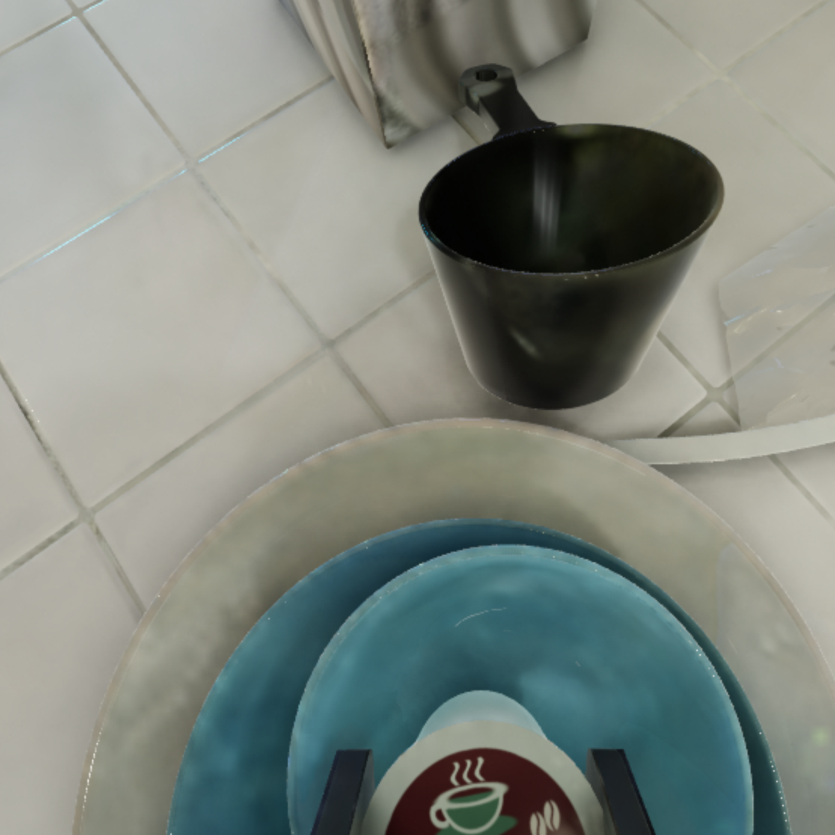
Which direction, left or right, aligns the end effector with the black measuring cup located at (x=612, y=231)? Answer: right
In the direction the gripper is pointing, how far off is the black measuring cup located at (x=612, y=231), in cm? Answer: 8.7 centimeters
